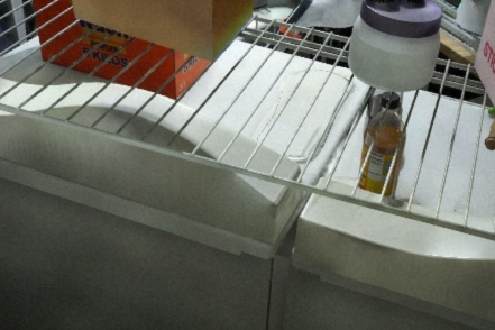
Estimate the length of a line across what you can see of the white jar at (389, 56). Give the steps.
Real size ≈ 9.8 cm
Edge pixels: (349, 47), (435, 66)
Apparent size = √((435 − 349)² + (66 − 47)²) = 88 px
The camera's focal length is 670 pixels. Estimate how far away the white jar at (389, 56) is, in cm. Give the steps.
Distance = focal length × real size / apparent size = 670 × 9.8 / 88 = 74.6 cm
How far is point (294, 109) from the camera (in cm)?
123.4
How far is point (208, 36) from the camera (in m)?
0.719
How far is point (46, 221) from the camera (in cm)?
107.9
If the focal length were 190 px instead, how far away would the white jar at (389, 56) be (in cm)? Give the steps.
Distance = focal length × real size / apparent size = 190 × 9.8 / 88 = 21.2 cm
